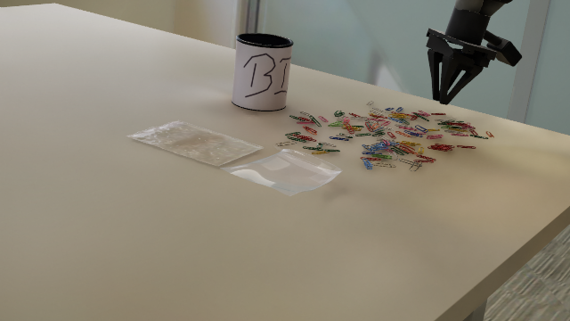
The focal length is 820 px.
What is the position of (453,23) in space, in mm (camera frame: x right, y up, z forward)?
(253, 205, 1232)

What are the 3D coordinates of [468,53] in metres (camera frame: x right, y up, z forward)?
(0.270, 0.156, 1.204)

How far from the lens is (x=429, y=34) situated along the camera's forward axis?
127.9 centimetres

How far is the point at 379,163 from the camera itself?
1.026m

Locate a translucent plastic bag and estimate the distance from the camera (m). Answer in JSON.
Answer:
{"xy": [293, 177], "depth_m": 0.889}

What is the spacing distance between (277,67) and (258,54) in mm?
33

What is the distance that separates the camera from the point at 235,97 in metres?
1.213

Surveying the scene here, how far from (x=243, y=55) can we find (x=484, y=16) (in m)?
0.362

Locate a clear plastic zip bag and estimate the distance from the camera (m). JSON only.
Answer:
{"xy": [177, 131], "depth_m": 1.064}

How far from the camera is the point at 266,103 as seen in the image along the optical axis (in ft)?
3.932

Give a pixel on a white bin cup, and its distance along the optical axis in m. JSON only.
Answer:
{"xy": [252, 78], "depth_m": 1.186}

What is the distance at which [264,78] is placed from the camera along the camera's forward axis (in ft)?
3.886

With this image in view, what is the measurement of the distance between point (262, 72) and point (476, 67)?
12.98 inches

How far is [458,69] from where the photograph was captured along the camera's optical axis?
1.284 metres

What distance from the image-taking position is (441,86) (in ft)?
4.116

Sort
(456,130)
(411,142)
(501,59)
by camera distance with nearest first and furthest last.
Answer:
(411,142) → (456,130) → (501,59)

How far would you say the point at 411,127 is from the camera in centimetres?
119.6

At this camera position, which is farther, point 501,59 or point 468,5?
point 501,59

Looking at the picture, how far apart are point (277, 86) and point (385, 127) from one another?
16.7cm

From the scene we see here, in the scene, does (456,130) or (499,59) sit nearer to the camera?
(456,130)
